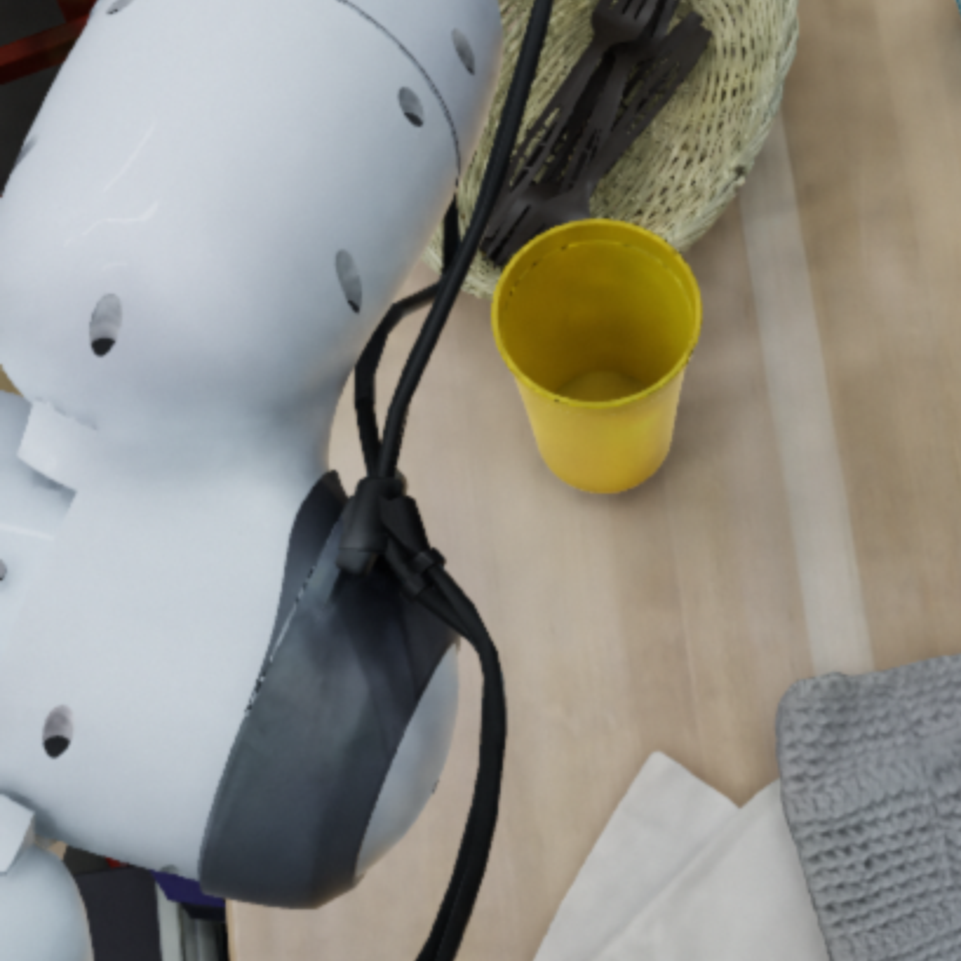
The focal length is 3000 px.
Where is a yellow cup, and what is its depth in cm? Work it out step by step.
Position in the image: (609, 358)
Edge pixels: (491, 326), (683, 377)
Apparent size = sqrt((683 - 491)^2 + (377 - 326)^2) = 199 px
True size ≈ 8.2 cm
Depth = focal length * true size / apparent size = 3000 * 8.2 / 199 = 123.6 cm
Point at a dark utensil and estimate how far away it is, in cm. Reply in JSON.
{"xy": [614, 97], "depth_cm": 138.9}
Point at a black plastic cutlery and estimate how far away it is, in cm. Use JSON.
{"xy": [628, 27], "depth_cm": 141.0}
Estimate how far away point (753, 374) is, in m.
1.357
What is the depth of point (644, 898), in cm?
125.1
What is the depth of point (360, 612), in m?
0.762
